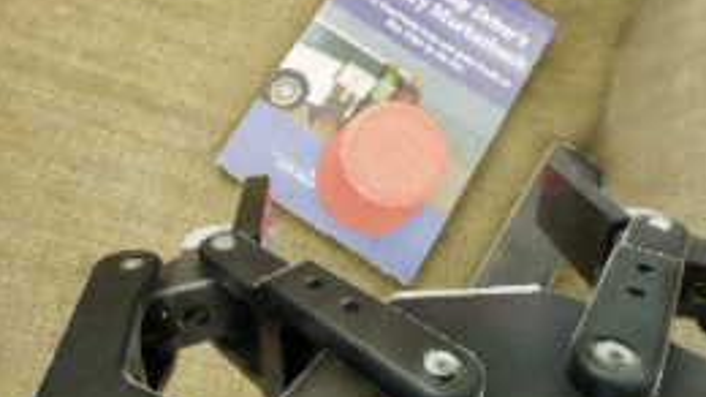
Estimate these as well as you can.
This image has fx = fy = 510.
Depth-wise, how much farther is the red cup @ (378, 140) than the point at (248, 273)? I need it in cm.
16.4
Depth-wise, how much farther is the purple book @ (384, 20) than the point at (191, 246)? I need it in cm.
24.4
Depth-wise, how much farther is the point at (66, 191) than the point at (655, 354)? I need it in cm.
24.4
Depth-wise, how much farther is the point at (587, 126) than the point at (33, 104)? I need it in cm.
6.5
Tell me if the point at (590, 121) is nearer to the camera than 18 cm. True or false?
false
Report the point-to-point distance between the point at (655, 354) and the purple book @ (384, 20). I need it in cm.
32.7
